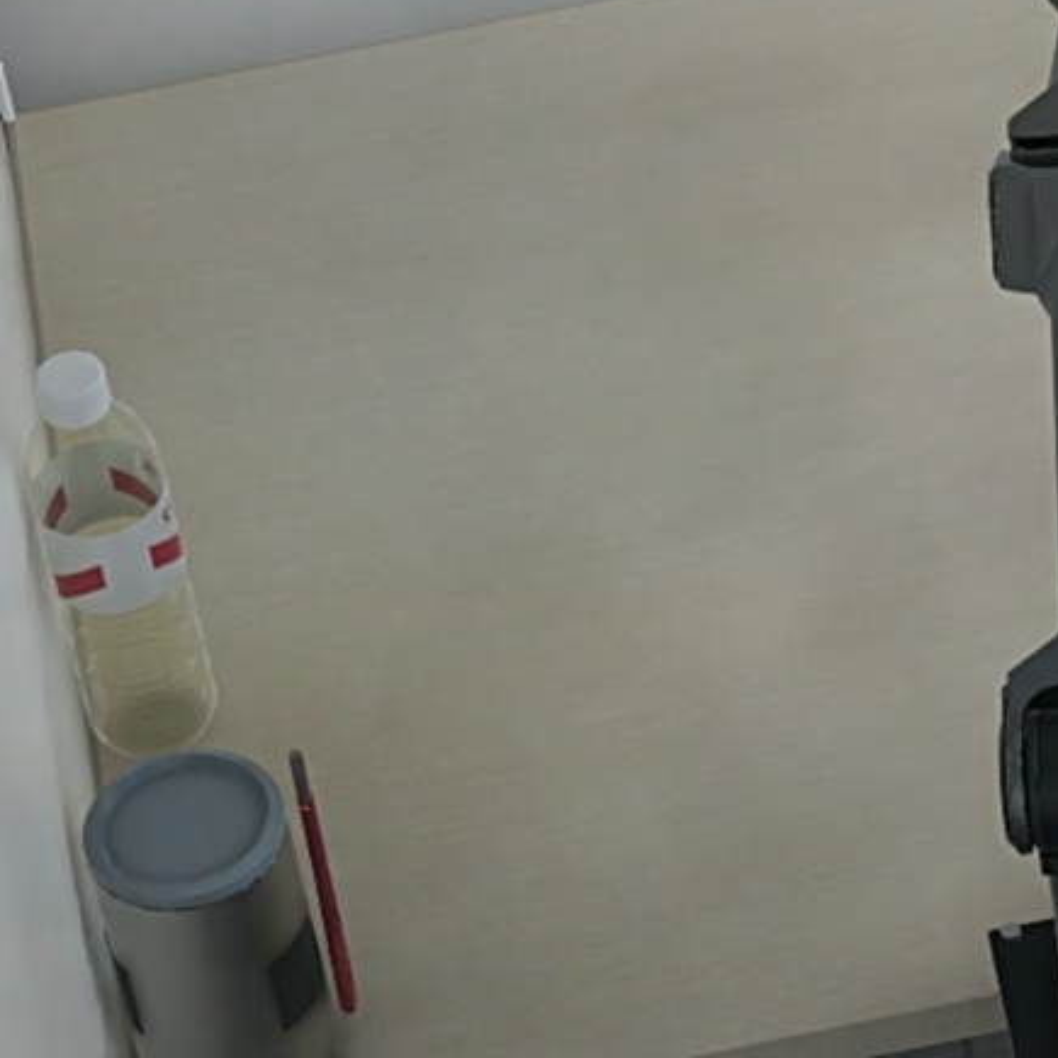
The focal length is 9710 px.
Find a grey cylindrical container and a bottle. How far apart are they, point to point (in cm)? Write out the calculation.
Grey cylindrical container: at (200, 847), depth ≈ 417.9 cm
Bottle: at (149, 645), depth ≈ 436.3 cm
Offset in the image plane ≈ 9.1 cm
Depth offset = 436.3 - 417.9 = 18.4 cm
Straight-line distance = sqrt(offset in the image plane^2 + depth offset^2) = sqrt(9.1^2 + 18.4^2) = 20.5 cm
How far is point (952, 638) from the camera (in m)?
4.43
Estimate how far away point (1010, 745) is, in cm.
411.0
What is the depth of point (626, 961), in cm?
430.3
